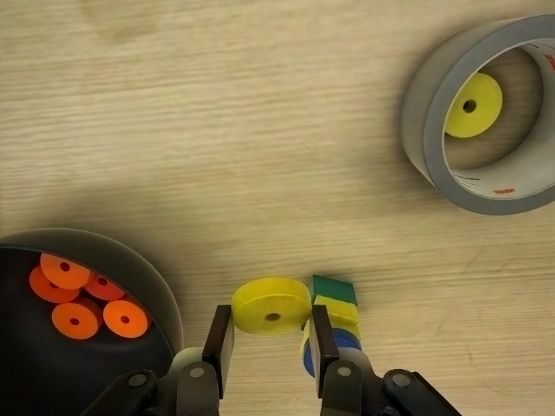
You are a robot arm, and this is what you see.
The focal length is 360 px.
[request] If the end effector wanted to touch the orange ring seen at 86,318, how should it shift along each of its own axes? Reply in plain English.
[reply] Shift 147 mm to the left, 67 mm down and 92 mm forward.
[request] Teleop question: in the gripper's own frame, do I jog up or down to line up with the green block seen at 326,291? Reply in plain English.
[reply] To aim directly at the green block seen at 326,291, the end effector must shift, in its own frame, down.
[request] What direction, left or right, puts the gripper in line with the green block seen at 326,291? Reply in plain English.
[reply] Right for the green block seen at 326,291.
